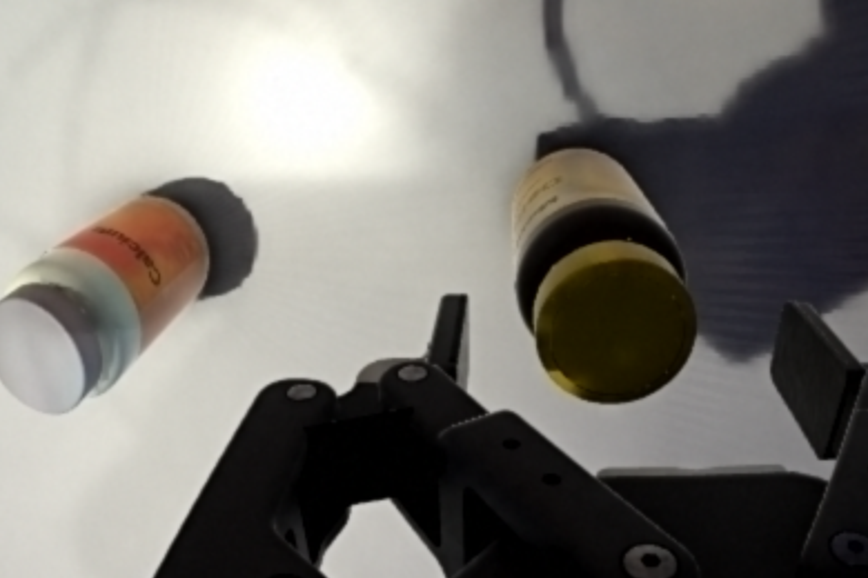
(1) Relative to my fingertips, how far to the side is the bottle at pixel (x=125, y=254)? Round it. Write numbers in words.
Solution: Sixteen centimetres to the left
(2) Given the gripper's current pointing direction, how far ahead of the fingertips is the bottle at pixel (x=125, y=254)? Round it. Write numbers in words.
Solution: Four centimetres
